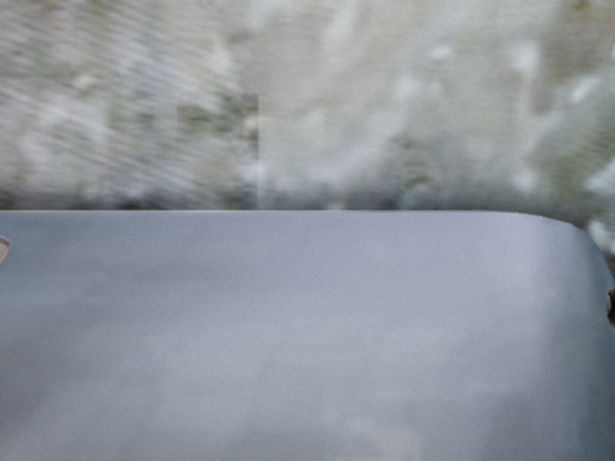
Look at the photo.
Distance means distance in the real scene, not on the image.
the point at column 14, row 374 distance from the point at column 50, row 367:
4 millimetres
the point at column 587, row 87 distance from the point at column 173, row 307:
80 millimetres
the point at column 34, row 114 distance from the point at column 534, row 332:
83 millimetres
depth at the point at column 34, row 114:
135 millimetres
